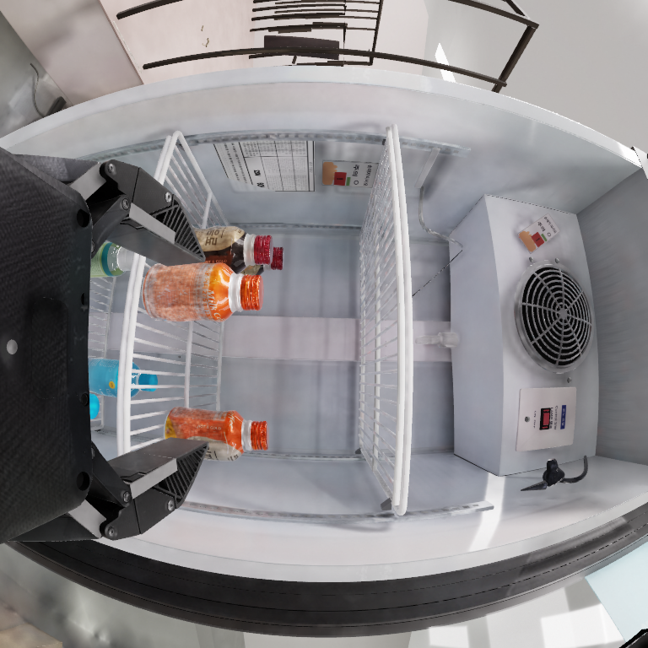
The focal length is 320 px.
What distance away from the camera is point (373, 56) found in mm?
850

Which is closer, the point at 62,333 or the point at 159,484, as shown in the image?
the point at 62,333

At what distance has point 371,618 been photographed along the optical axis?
148mm

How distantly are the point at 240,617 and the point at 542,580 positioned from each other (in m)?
0.220

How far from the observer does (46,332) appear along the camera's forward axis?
0.180 feet

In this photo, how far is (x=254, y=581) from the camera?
6.87 inches

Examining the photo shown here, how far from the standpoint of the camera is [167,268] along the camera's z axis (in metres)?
0.314

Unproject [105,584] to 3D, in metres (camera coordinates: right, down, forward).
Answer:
(-0.160, 0.190, 0.143)

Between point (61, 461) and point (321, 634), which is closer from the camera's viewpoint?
point (61, 461)

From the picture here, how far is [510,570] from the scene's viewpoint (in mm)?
168

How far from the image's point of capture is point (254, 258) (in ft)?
1.271

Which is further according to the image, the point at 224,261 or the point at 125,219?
the point at 224,261

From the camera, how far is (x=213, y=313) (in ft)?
1.044

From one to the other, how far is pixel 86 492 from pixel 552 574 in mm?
298

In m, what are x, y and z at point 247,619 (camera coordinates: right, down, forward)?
(-0.049, 0.191, 0.144)

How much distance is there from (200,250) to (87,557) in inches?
9.90

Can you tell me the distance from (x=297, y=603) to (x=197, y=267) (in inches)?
12.34

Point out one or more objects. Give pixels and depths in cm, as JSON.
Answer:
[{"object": "orange capped bottle", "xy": [197, 281], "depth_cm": 30.8}]
